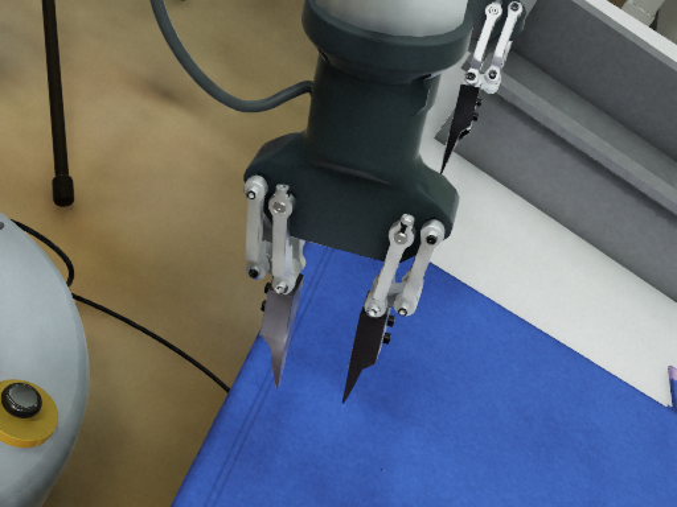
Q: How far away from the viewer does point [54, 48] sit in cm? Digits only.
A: 200.5
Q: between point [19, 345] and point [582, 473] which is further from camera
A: point [19, 345]
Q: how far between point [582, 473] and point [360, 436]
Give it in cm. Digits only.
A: 16.4
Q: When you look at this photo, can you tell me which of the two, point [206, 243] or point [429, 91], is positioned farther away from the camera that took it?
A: point [206, 243]
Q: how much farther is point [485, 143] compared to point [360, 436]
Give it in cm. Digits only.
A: 29.5
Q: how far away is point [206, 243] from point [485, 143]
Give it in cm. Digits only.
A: 105.5
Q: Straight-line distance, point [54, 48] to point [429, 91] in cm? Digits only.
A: 159.6
